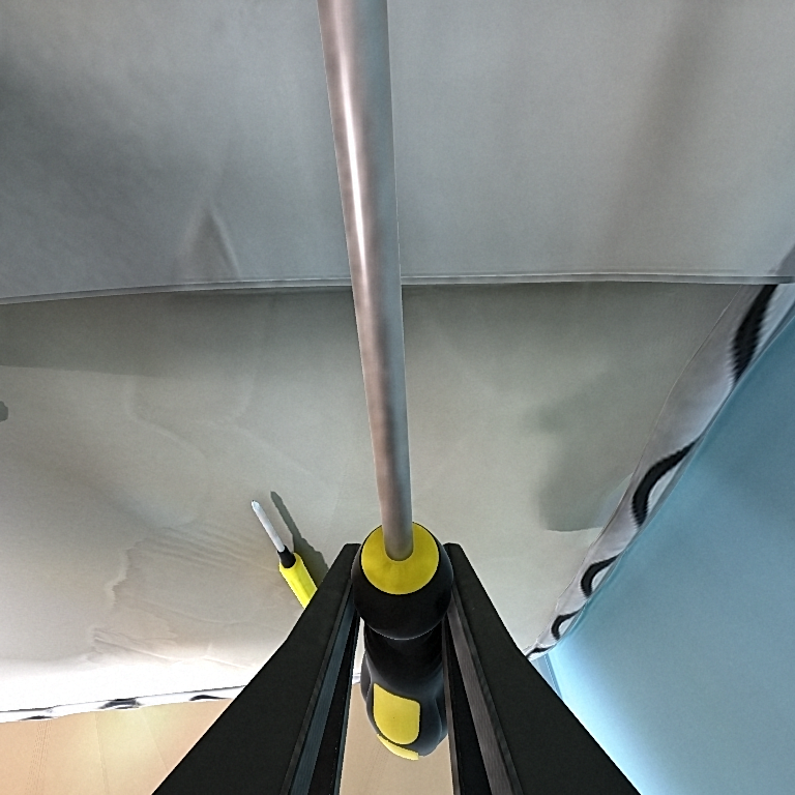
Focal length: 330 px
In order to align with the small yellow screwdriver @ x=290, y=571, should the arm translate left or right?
Left

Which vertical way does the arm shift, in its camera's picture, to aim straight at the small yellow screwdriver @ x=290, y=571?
Down

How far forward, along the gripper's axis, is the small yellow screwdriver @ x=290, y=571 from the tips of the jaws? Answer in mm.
78 mm

